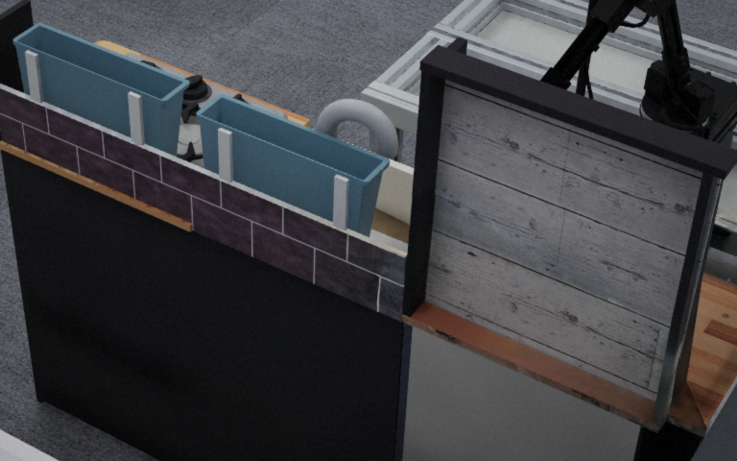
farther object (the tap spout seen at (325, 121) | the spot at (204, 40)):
the spot at (204, 40)
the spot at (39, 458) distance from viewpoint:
4.7 ft
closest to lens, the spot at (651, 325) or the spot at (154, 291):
the spot at (651, 325)
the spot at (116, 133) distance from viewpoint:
6.5 ft
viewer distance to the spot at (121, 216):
6.8 ft
